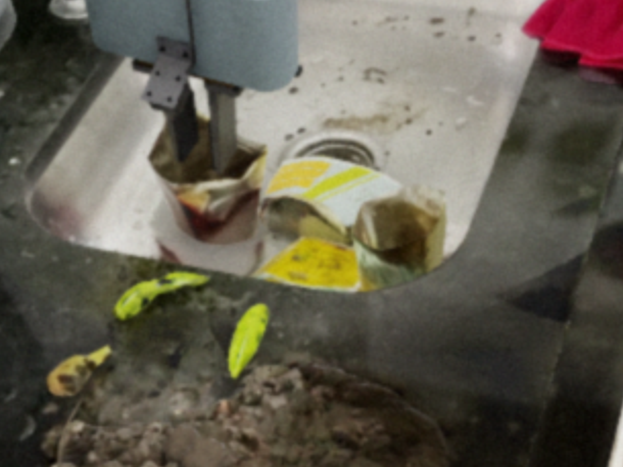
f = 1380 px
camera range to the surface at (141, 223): 113.7 cm
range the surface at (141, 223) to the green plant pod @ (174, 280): 25.0 cm
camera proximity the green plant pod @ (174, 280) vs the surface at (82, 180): The green plant pod @ (174, 280)
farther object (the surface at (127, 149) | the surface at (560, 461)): The surface at (127, 149)
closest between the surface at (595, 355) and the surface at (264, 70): The surface at (595, 355)
